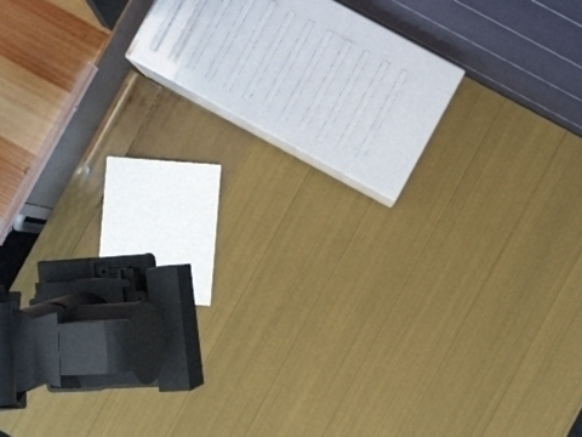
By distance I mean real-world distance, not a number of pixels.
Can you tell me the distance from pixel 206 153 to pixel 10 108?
0.22 meters

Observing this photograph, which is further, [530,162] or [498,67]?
[530,162]

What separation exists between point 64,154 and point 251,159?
0.617 ft

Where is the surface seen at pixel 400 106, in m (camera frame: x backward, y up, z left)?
(-1.229, 0.102, -0.100)

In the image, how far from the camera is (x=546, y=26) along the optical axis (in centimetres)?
100.2

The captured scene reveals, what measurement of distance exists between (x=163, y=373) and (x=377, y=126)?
0.36 m

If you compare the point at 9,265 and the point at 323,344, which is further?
the point at 9,265

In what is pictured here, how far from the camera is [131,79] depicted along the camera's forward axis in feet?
4.45

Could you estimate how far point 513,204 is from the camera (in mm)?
1341

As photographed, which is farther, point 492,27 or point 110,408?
point 110,408

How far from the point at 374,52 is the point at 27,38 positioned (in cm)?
31.4

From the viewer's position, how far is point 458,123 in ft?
4.42

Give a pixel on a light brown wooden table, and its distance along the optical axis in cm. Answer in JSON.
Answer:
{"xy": [72, 204], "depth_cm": 135.5}

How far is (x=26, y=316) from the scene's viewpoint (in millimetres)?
915

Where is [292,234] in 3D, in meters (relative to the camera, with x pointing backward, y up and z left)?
(-1.350, -0.016, -0.002)

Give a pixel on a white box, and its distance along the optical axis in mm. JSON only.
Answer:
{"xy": [359, 102], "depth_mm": 1231}

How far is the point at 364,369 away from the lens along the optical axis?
1341 millimetres

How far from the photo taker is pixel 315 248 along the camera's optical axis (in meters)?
1.35

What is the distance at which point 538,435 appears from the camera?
133.1cm
